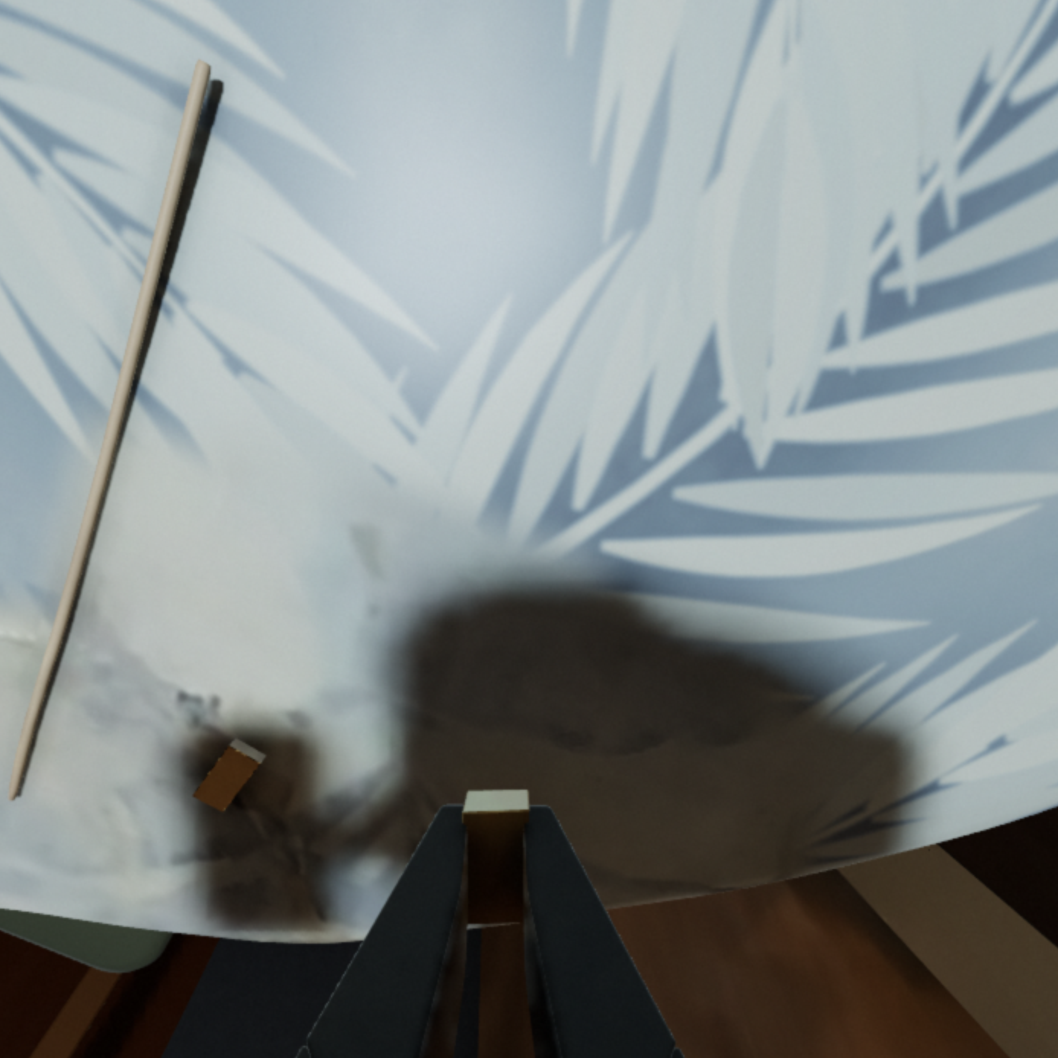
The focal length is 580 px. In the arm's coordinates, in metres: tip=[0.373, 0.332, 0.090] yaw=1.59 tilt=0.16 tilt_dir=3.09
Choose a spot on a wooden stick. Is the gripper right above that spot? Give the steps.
Wooden stick: pixel (64, 609)
Spot straight below the gripper: (494, 630)
Gap right in the image ≈ -0.112 m
Gap up in the image ≈ 0.008 m
Image right, in the arm's axes = (cos(yaw), sin(yaw)) = (cos(1.59), sin(1.59)) = (-0.019, 1.000)
Image up, in the arm's axes = (-sin(yaw), cos(yaw)) = (-1.000, -0.019)
Move = gap right × image right + gap up × image up = -0.112 × (-0.019, 1.000) + 0.008 × (-1.000, -0.019) = (-0.006, -0.112) m
New position = tip + move = (0.373, 0.332) + (-0.006, -0.112) = (0.367, 0.220) m
Distance to move = √((-0.006)² + (-0.112)²) = 0.112 m
Lined up (within 0.02 m)? 0.112 ≥ 0.02, so no
